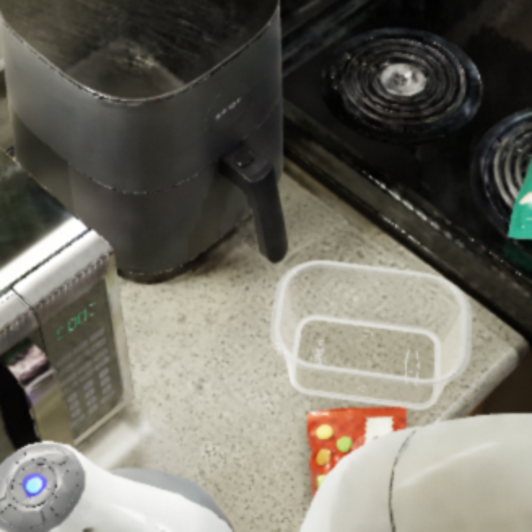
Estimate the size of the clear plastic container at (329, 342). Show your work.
Actual size ≈ 20.0 cm
Edge pixels: (270, 321), (471, 347)
Apparent size = √((471 - 270)² + (347 - 321)²) = 203 px
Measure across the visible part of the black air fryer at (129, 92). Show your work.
Actual size ≈ 29.0 cm
Edge pixels: (9, 108), (281, 74)
Apparent size = √((281 - 9)² + (108 - 74)²) = 274 px
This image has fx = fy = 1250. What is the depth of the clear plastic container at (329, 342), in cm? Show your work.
Depth = focal length × actual size / apparent size = 1250 × 20.0 / 203 = 123.2 cm
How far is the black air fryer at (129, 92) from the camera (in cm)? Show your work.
Depth = focal length × actual size / apparent size = 1250 × 29.0 / 274 = 132.3 cm
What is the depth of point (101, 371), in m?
1.17
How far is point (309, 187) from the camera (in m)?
1.47
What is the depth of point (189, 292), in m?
1.38
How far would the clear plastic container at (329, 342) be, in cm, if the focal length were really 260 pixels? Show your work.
Depth = focal length × actual size / apparent size = 260 × 20.0 / 203 = 25.6 cm
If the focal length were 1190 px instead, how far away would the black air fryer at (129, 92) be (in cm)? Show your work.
Depth = focal length × actual size / apparent size = 1190 × 29.0 / 274 = 125.9 cm
